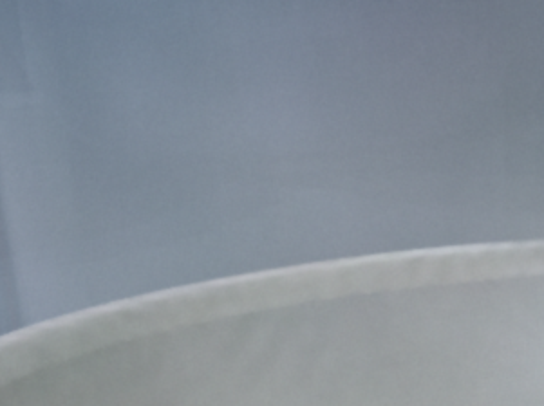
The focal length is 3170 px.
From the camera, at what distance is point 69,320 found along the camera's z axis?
442 millimetres

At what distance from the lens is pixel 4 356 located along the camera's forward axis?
0.427 metres

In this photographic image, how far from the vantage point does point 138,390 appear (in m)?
0.446

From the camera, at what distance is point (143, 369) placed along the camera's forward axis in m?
0.448

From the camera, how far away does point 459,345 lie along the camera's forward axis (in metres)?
0.472
